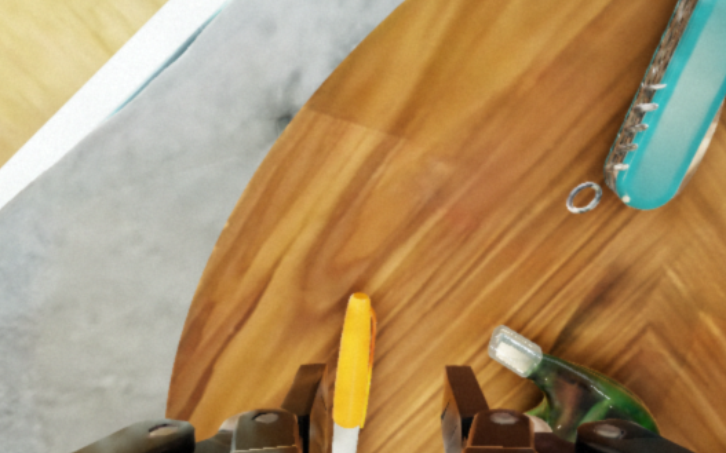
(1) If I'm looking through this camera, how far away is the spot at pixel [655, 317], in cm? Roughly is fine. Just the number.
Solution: 23
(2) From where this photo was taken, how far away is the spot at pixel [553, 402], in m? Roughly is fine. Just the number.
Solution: 0.22
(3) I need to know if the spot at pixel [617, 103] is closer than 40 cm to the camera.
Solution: Yes
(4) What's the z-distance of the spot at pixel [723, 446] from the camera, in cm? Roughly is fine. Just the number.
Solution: 24
